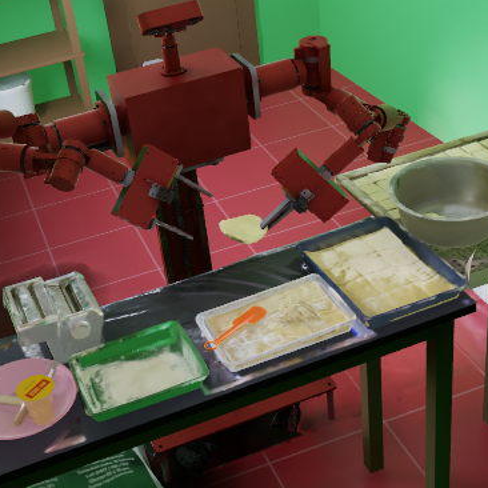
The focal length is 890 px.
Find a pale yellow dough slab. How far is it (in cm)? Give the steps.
Location: (242, 339)
Edge pixels: (226, 337), (331, 300)
Apparent size = sqrt((331 - 226)**2 + (337 - 300)**2) = 111 px
Actual size ~ 25.3 cm
Depth = focal length * actual size / apparent size = 890 * 25.3 / 111 = 202.9 cm
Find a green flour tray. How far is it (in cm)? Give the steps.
Location: (164, 363)
Edge pixels: (77, 391), (197, 349)
Apparent size = sqrt((197 - 77)**2 + (391 - 349)**2) = 127 px
Actual size ~ 25.9 cm
Depth = focal length * actual size / apparent size = 890 * 25.9 / 127 = 181.5 cm
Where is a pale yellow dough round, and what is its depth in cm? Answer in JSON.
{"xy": [238, 227], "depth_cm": 200.0}
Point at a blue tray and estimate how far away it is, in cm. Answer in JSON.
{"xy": [410, 242], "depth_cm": 209.8}
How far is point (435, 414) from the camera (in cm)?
209.0
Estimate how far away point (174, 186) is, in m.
2.556
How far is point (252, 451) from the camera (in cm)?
260.9
